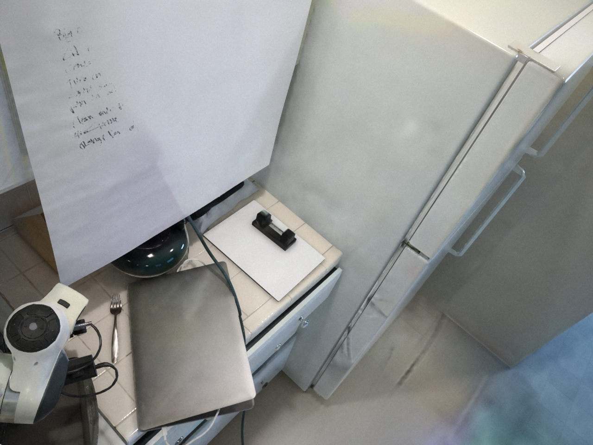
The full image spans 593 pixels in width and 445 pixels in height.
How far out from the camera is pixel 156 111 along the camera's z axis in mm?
830

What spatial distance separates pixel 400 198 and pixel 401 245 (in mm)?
156

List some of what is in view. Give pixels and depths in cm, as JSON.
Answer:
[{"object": "black stand", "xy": [261, 220], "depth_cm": 136.4}, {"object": "grey laptop", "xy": [170, 369], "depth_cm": 103.7}, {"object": "fork", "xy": [115, 347], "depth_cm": 106.8}, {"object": "white board", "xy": [239, 243], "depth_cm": 133.8}]

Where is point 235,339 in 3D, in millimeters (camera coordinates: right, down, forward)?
(-141, 269, 1078)

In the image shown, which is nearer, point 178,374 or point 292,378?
point 178,374

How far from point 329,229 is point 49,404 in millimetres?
884

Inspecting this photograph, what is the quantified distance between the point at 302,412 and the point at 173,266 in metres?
1.133

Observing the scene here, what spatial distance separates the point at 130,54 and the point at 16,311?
0.417m

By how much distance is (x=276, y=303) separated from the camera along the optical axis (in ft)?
4.103

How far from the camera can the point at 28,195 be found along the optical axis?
1.184 meters

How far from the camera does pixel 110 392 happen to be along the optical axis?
1012 millimetres

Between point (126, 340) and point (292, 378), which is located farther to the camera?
point (292, 378)

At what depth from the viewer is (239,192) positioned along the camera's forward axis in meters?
1.456

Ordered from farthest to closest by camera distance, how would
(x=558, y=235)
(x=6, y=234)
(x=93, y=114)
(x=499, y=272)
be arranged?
(x=499, y=272) → (x=558, y=235) → (x=6, y=234) → (x=93, y=114)

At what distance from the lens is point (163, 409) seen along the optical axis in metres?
0.987

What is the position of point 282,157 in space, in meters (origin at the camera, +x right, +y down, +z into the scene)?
(-0.040, -0.192, 1.382)

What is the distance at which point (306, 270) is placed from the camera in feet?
4.384

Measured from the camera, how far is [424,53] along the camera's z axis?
0.950m
